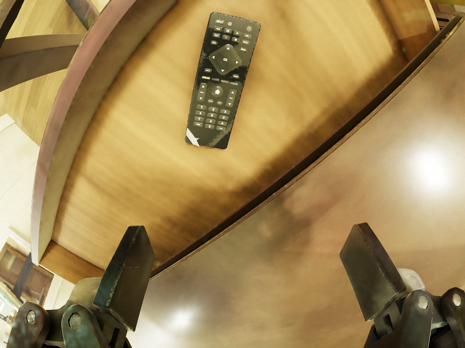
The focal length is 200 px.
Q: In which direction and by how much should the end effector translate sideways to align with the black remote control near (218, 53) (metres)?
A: 0.023 m left
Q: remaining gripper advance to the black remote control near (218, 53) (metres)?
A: 0.160 m
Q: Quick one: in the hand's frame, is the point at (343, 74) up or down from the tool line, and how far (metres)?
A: 0.071 m up
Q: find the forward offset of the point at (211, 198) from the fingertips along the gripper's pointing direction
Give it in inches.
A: 8.1 in
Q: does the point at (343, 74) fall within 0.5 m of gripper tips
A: yes
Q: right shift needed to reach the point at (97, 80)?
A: no
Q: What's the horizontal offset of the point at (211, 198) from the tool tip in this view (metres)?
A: 0.042 m left
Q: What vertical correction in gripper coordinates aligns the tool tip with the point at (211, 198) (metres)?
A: 0.139 m down
